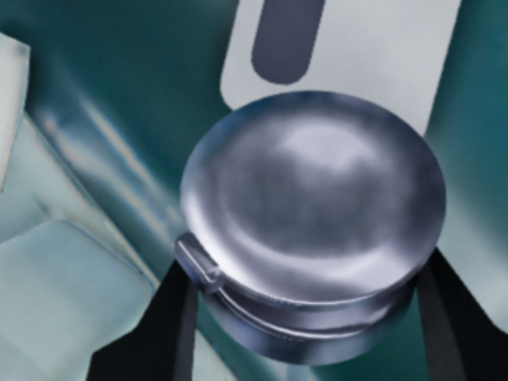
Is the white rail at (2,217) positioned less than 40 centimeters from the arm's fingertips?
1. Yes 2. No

1

